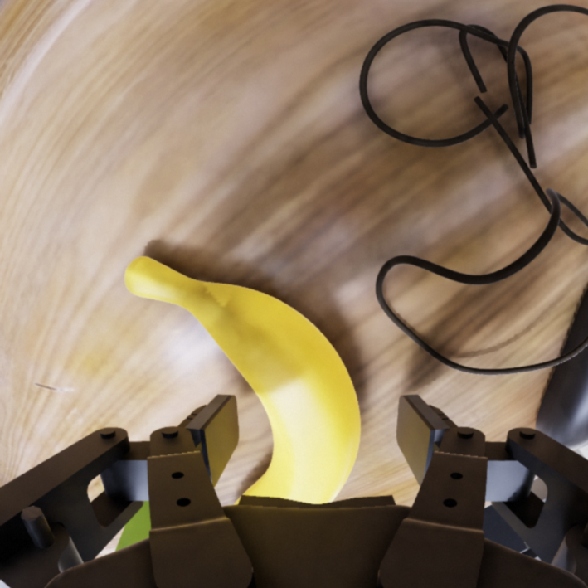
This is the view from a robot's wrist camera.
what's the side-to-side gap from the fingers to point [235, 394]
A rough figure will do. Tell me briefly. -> Looks like 4 cm to the left.
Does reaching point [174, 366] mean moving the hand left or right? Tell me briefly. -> Left for point [174, 366].
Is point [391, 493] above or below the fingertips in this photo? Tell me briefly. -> In the photo, point [391, 493] is below the fingertips.
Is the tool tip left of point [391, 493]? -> yes
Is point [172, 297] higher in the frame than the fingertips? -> Yes.
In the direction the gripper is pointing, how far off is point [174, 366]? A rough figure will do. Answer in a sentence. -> It's 1 cm.
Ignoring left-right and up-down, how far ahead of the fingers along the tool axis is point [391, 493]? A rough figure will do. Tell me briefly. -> Around 5 cm forward.
